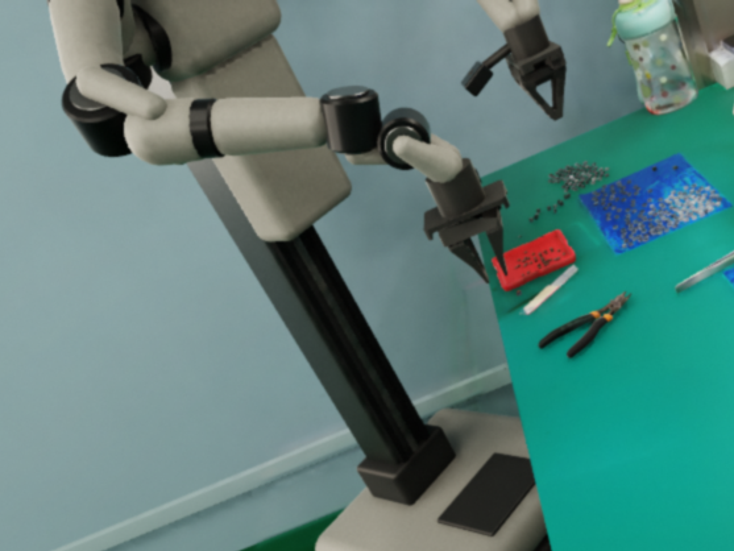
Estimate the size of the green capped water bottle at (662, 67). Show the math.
True size ≈ 12.5 cm
Endpoints: (652, 33), (676, 110)
Size in pixels = √((676 − 652)² + (110 − 33)²) = 81 px
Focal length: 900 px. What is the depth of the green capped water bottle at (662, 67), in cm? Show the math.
Distance from the camera = focal length × true size / size in pixels = 900 × 12.5 / 81 = 138.9 cm
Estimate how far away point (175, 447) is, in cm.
212.7
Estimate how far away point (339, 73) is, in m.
1.750
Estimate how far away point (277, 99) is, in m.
0.977
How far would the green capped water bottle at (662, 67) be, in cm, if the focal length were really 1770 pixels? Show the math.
Distance from the camera = focal length × true size / size in pixels = 1770 × 12.5 / 81 = 273.1 cm
